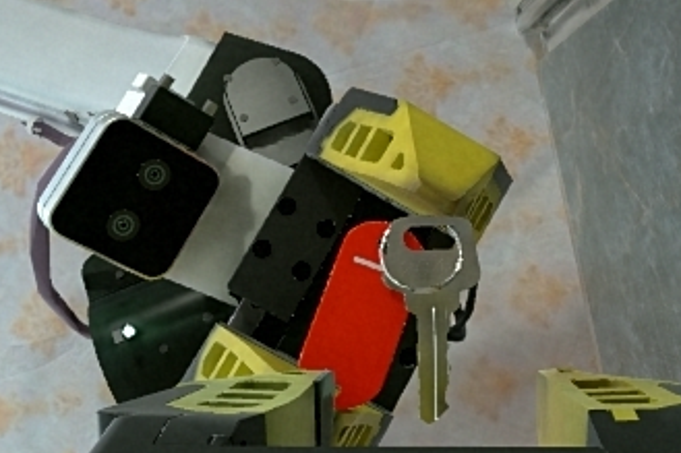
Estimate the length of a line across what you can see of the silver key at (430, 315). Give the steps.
True span: about 5.1 cm
Edges: (430, 217), (430, 423)
Apparent span = 423 - 217 = 206 px
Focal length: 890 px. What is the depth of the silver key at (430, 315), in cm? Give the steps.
Distance from the camera = focal length * true span / apparent span = 890 * 5.1 / 206 = 22.0 cm
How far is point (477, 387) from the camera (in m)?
0.81
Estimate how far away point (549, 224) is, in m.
0.83
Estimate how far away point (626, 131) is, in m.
0.57
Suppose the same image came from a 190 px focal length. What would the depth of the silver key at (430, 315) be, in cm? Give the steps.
Distance from the camera = focal length * true span / apparent span = 190 * 5.1 / 206 = 4.7 cm
